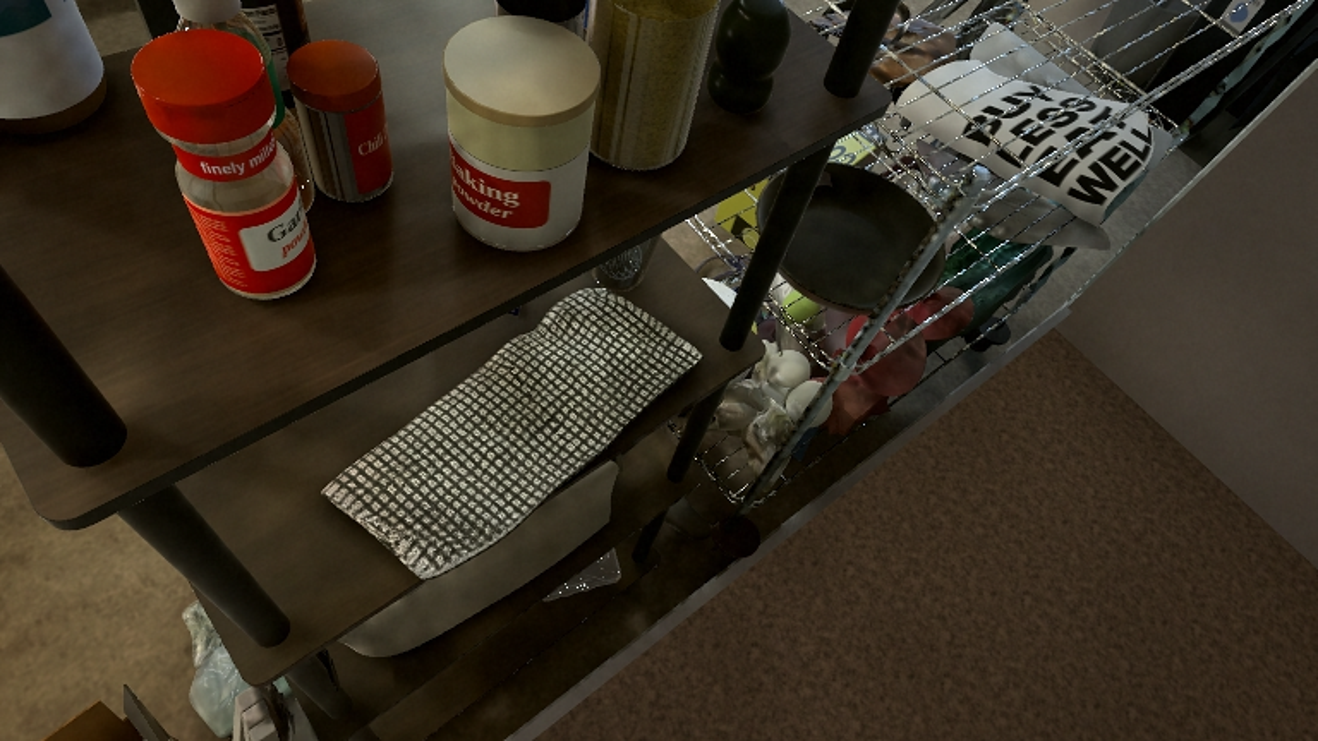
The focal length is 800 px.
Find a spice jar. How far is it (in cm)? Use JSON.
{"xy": [254, 239], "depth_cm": 38.8}
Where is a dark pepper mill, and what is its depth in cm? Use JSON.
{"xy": [735, 86], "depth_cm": 55.4}
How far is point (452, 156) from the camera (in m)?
0.446
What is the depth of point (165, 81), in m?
0.325
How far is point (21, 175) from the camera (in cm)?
44.5
